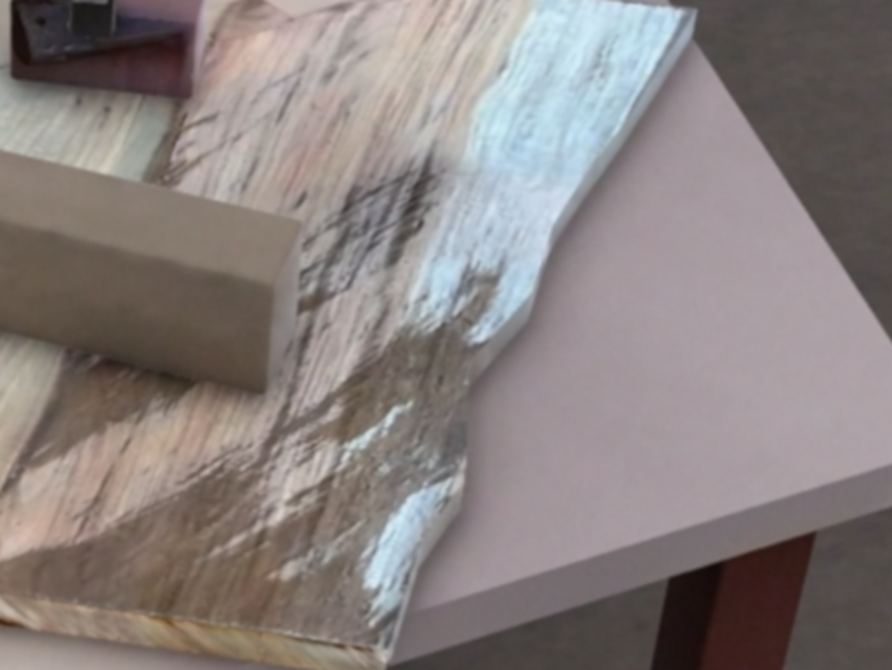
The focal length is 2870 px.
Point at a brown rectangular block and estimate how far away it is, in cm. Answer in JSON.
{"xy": [72, 235], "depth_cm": 127.8}
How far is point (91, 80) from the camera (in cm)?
147.3
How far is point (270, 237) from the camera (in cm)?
128.9
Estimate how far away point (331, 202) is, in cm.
142.3
